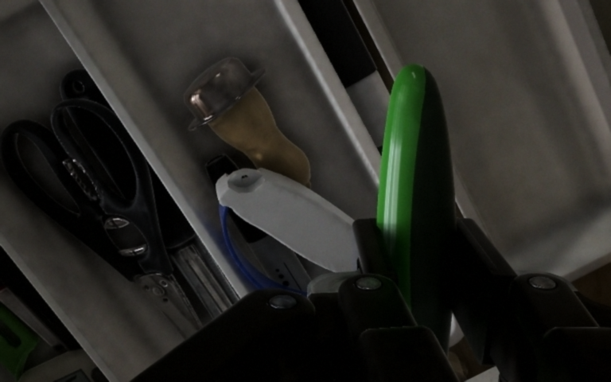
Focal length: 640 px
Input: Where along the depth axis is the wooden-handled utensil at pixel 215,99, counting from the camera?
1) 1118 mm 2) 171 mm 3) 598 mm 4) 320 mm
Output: 4
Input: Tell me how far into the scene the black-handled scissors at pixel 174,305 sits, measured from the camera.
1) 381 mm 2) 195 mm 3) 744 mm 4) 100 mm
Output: 1
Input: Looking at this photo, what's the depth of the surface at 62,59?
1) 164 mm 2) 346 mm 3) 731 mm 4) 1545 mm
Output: 2
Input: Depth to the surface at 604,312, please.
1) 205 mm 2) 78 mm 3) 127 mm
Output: 3
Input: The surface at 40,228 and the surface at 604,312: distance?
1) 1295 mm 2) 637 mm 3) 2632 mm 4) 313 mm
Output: 4
